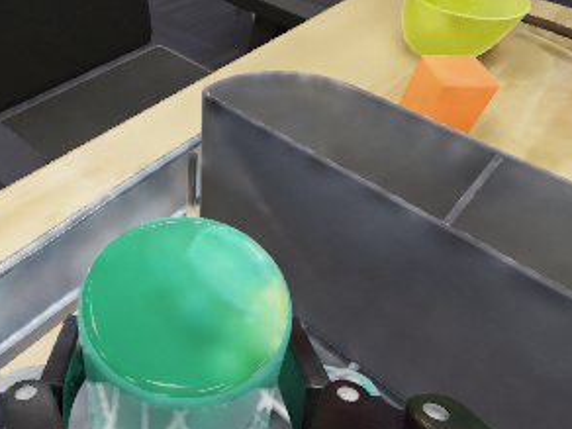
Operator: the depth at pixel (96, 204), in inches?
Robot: 6.2 in.
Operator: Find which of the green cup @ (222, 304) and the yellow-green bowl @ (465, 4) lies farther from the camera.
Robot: The yellow-green bowl.
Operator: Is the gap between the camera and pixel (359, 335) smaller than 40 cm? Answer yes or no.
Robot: Yes.
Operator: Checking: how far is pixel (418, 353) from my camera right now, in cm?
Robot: 18.0 cm.
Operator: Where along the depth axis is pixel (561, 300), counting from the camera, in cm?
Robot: 13.3 cm.
